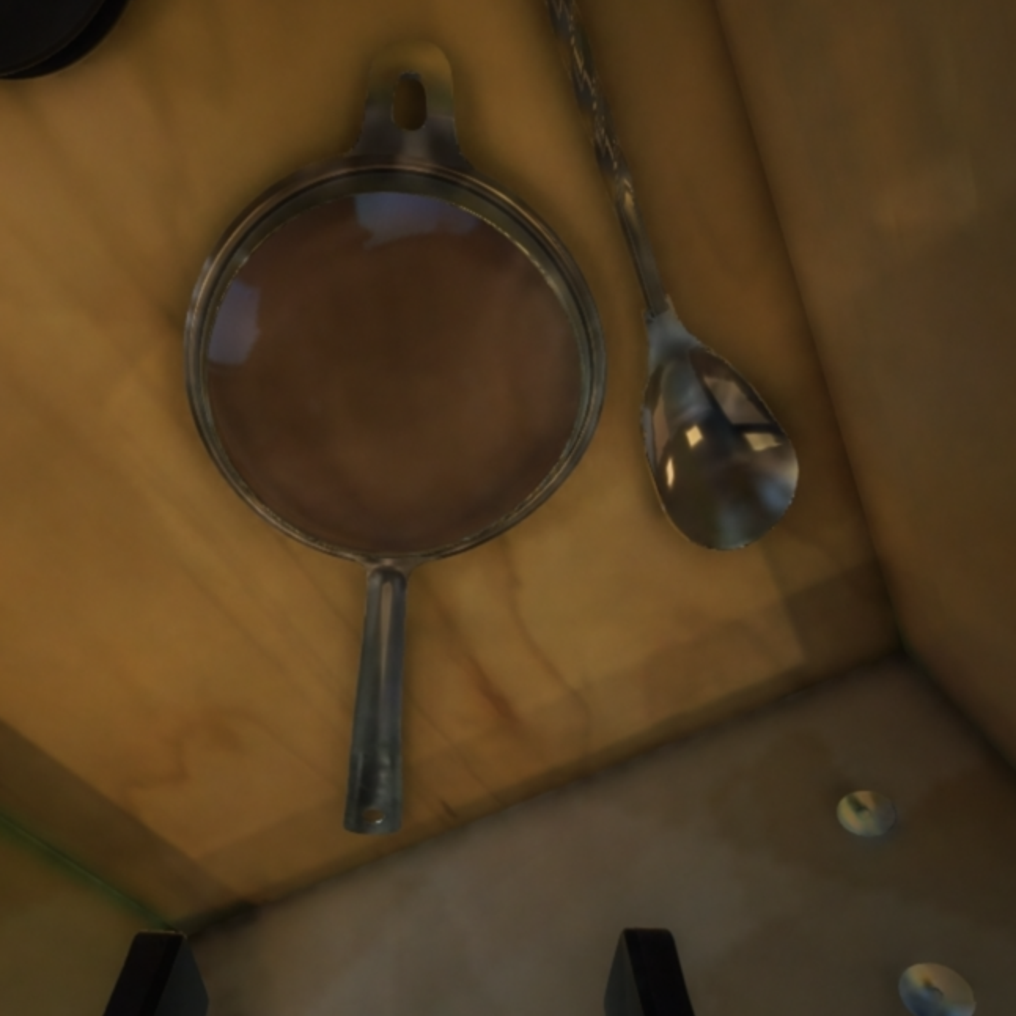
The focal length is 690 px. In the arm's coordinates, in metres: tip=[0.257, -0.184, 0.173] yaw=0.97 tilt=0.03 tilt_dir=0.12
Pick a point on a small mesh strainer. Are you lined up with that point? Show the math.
Small mesh strainer: pixel (415, 384)
Where the gripper would land: (414, 635)
Offset right in the image ≈ 0.002 m
Offset up in the image ≈ 0.068 m
Image right, in the arm's axes = (cos(yaw), sin(yaw)) = (cos(0.97), sin(0.97)) = (0.565, 0.825)
Image up, in the arm's axes = (-sin(yaw), cos(yaw)) = (-0.825, 0.565)
Move = offset right × image right + offset up × image up = 0.002 × (0.565, 0.825) + 0.068 × (-0.825, 0.565) = (-0.055, 0.040) m
Goal = tip + move = (0.257, -0.184) + (-0.055, 0.040) = (0.202, -0.144) m
Distance to move = √((-0.055)² + 0.040²) = 0.068 m
Lined up (within 0.02 m)? 0.068 ≥ 0.02, so no
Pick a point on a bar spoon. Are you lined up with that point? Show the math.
Bar spoon: pixel (686, 442)
Where the gripper would land: (414, 635)
Offset right in the image ≈ 0.055 m
Offset up in the image ≈ 0.050 m
Image right, in the arm's axes = (cos(yaw), sin(yaw)) = (cos(0.97), sin(0.97)) = (0.565, 0.825)
Image up, in the arm's axes = (-sin(yaw), cos(yaw)) = (-0.825, 0.565)
Move = offset right × image right + offset up × image up = 0.055 × (0.565, 0.825) + 0.050 × (-0.825, 0.565) = (-0.010, 0.074) m
Goal = tip + move = (0.257, -0.184) + (-0.010, 0.074) = (0.247, -0.110) m
Distance to move = √((-0.010)² + 0.074²) = 0.075 m
Lined up (within 0.02 m)? 0.075 ≥ 0.02, so no
